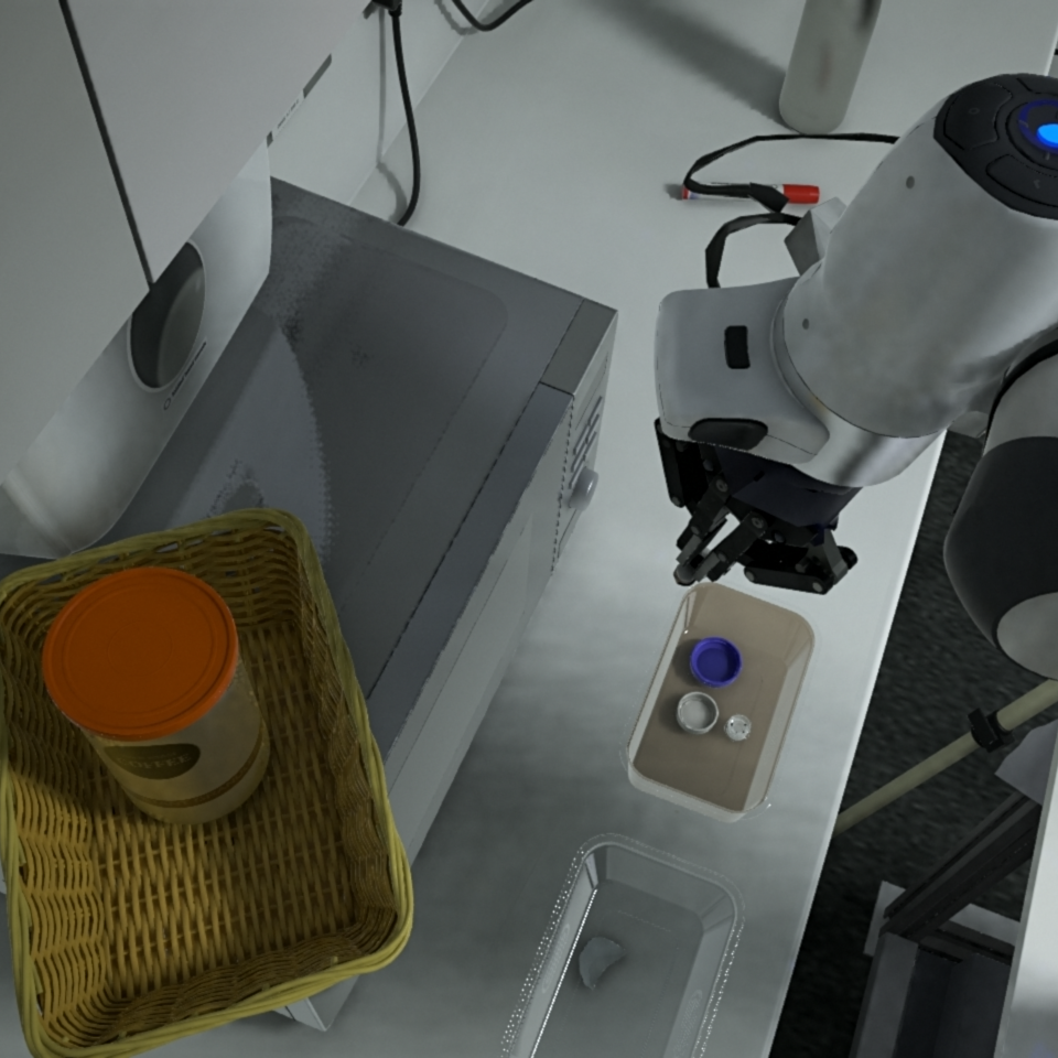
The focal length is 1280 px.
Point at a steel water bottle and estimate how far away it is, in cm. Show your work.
Pixel: (827, 96)
Edge pixels: (791, 53), (859, 71)
Size in pixels = sqrt((859 - 791)^2 + (71 - 53)^2) = 70 px
Physical size ≈ 6.8 cm
Depth = focal length * physical size / size in pixels = 1280 * 6.8 / 70 = 124.3 cm
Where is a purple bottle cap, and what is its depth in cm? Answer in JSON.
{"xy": [708, 657], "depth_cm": 98.7}
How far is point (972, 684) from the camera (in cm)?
201.9
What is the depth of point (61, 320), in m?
0.275
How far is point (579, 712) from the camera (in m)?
0.955
